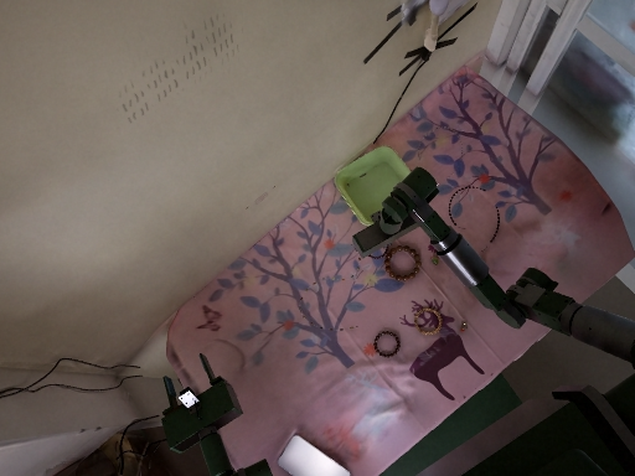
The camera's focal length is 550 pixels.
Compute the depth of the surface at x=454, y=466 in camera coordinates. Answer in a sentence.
From the look of it, the surface at x=454, y=466 is 0.730 metres from the camera.
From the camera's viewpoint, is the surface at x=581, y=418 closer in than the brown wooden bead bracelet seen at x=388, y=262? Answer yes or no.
yes
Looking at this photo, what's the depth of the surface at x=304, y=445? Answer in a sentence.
The camera's distance to the surface at x=304, y=445 comes out to 1.272 metres.
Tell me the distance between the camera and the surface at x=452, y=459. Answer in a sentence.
The camera's distance to the surface at x=452, y=459 comes out to 0.789 metres.
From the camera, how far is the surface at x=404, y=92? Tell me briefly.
The surface at x=404, y=92 sits 1.327 metres from the camera.
